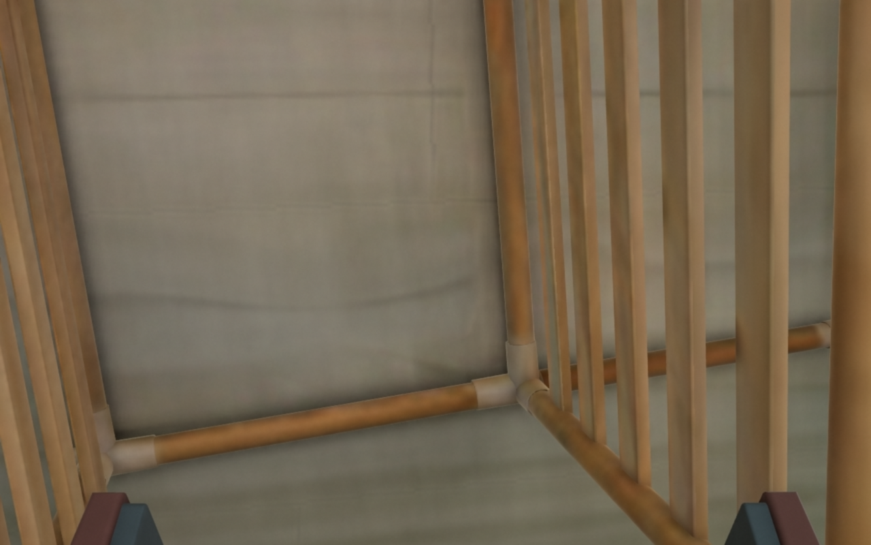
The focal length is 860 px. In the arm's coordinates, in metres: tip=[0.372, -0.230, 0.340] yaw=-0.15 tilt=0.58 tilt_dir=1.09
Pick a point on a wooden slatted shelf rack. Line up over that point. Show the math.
Wooden slatted shelf rack: at (852, 376)
Spot straight below the gripper: (298, 189)
Error right in the picture ≈ 0.126 m
Error up in the picture ≈ -0.018 m
Picture right, in the arm's axes = (cos(yaw), sin(yaw)) = (cos(-0.15), sin(-0.15)) = (0.989, -0.149)
Picture up, in the arm's axes = (-sin(yaw), cos(yaw)) = (0.149, 0.989)
Move = error right * picture right + error up * picture up = 0.126 * (0.989, -0.149) + (-0.018) * (0.149, 0.989) = (0.122, -0.037) m
New position = tip + move = (0.372, -0.230) + (0.122, -0.037) = (0.494, -0.267) m
Distance to move = sqrt(0.122^2 + (-0.037)^2) = 0.127 m
Lined up before the move (within 0.02 m)? 0.127 >= 0.02, so no
